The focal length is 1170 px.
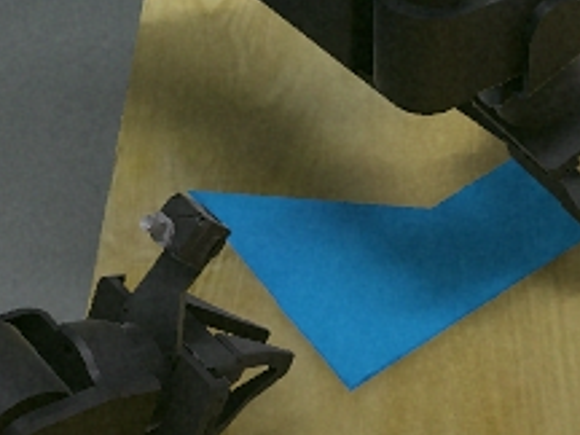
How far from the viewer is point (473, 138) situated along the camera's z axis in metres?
0.823

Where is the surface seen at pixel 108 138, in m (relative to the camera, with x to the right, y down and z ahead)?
(-0.296, -0.128, 1.956)

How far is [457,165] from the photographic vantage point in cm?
81.0

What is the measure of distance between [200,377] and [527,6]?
24.8 centimetres

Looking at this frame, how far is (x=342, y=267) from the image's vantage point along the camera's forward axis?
76.7cm

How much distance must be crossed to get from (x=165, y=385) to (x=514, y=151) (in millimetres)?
257

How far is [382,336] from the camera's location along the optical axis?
0.725m

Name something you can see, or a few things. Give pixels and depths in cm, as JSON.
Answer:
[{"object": "blue paper sheet", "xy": [291, 248], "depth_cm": 78.5}]

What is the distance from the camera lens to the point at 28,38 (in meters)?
2.150

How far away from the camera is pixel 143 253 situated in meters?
0.809

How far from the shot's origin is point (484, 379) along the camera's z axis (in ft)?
2.291

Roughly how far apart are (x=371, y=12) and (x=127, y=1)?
161.1 cm

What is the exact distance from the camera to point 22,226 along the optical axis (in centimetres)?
186.5

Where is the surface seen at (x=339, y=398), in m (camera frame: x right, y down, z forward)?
(0.030, 0.111, 0.708)

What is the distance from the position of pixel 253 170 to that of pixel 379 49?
252 millimetres
